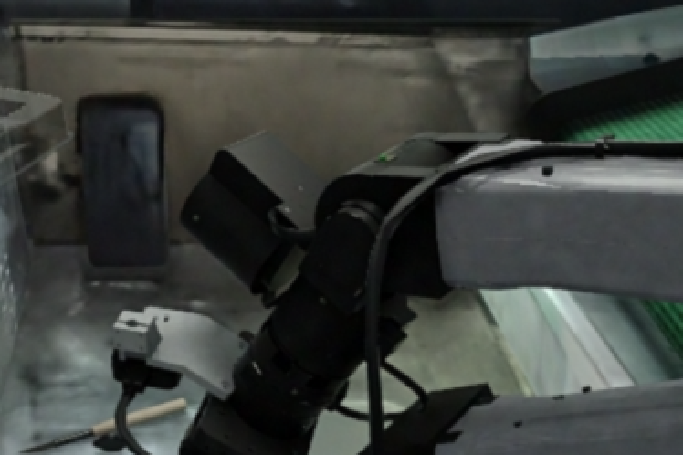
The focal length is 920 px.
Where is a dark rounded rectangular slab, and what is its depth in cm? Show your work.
Location: (136, 148)
Opposite edges: (120, 91), (128, 266)
Span in the image = √((128 − 120)² + (266 − 91)²) = 175 px
Physical span ≈ 17.0 cm
Depth = focal length × physical span / span in the image = 920 × 17.0 / 175 = 89.4 cm
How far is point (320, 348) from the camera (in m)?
0.48
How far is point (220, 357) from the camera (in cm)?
54.1
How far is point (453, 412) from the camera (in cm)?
47.7
